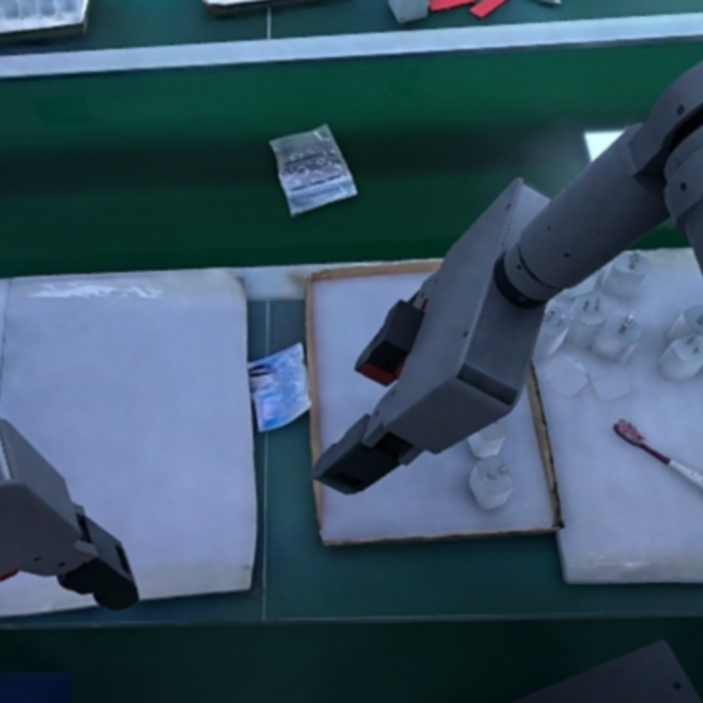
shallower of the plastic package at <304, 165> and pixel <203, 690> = the plastic package at <304, 165>
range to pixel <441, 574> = 29.4 inches
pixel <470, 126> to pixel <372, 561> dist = 26.4 inches
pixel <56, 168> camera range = 42.0 inches
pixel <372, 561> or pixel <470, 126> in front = pixel <372, 561>
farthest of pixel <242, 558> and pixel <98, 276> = pixel <98, 276>
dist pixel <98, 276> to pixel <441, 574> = 22.7 inches
